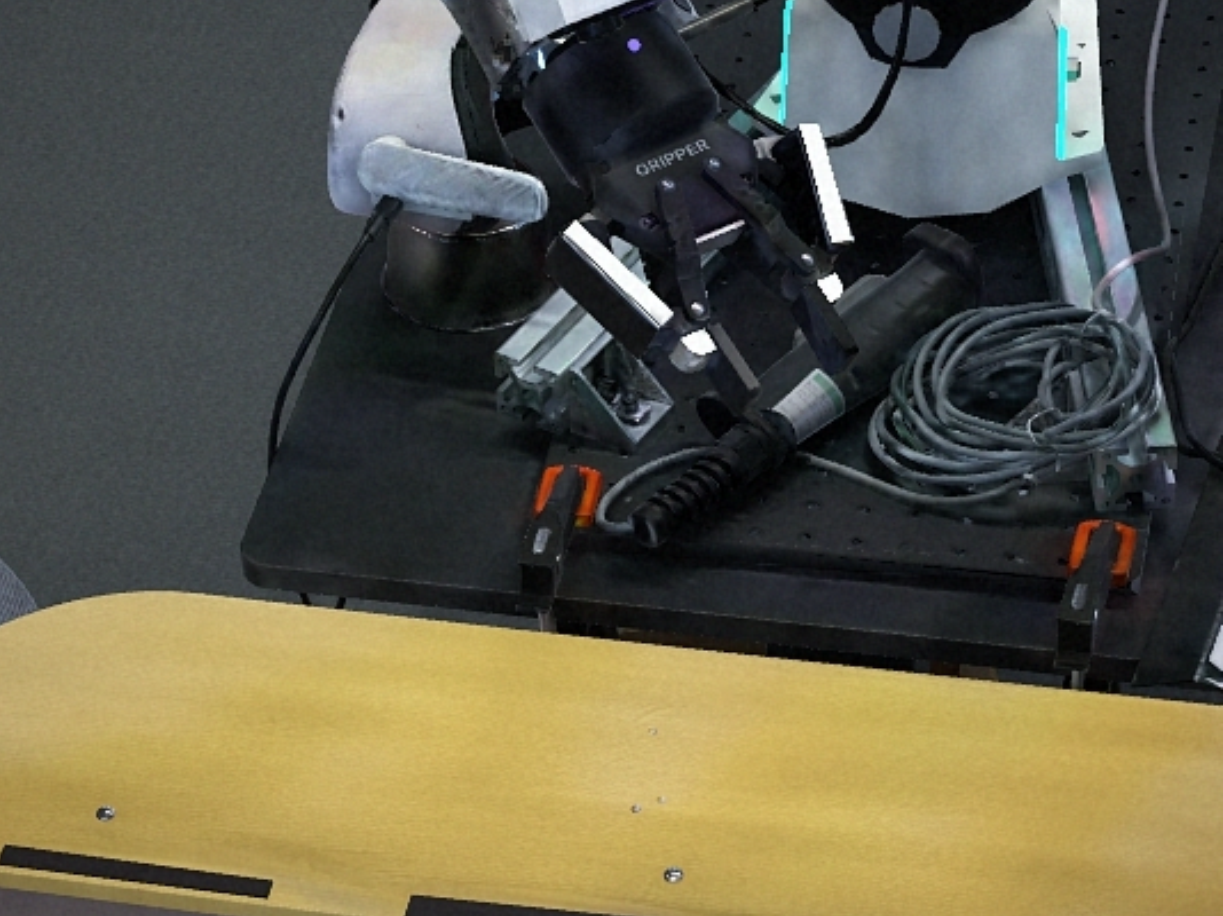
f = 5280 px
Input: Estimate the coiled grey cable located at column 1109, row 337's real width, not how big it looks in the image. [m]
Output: 0.14 m
